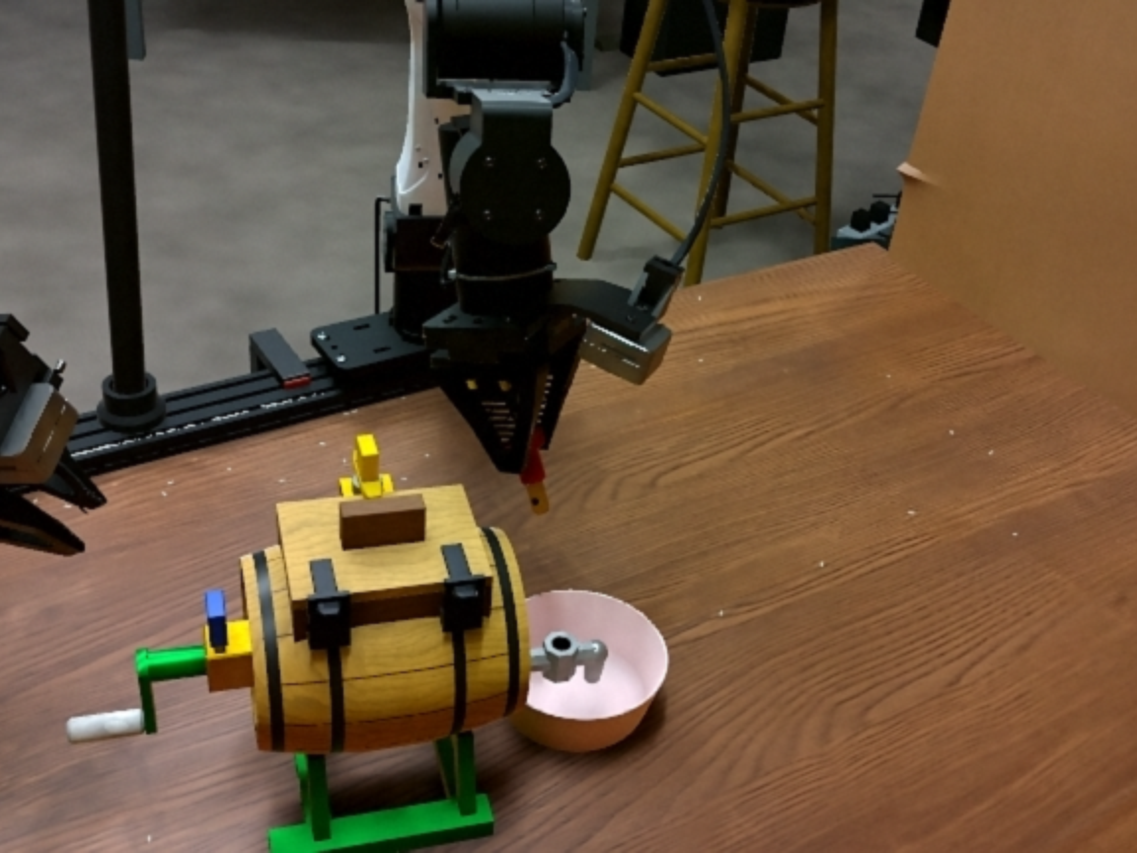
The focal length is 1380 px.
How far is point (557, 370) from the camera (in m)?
0.841
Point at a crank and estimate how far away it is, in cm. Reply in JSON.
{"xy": [117, 725], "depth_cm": 79.3}
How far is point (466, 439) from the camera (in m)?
1.175
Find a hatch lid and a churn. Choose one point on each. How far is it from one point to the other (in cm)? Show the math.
Hatch lid: at (316, 538), depth ≈ 76.4 cm
Churn: at (460, 680), depth ≈ 76.6 cm
Gap in the image plane ≈ 11.2 cm
Depth gap = 76.6 - 76.4 = 0.2 cm
Distance = √(gap in the image plane² + depth gap²) = √(11.2² + 0.2²) = 11.2 cm
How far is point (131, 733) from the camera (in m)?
0.797
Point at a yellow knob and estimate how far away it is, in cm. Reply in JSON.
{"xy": [370, 478], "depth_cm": 79.7}
